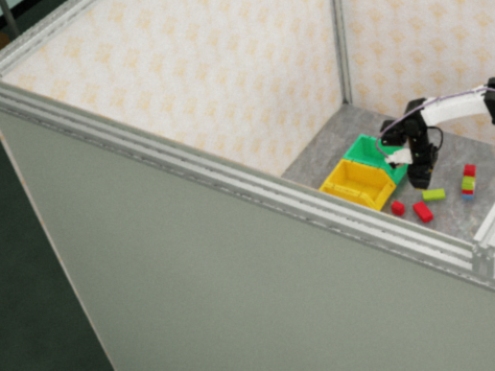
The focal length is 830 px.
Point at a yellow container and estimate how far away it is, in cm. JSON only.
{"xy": [370, 186], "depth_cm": 253.8}
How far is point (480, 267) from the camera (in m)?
1.071
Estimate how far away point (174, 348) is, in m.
1.895
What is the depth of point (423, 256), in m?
1.109
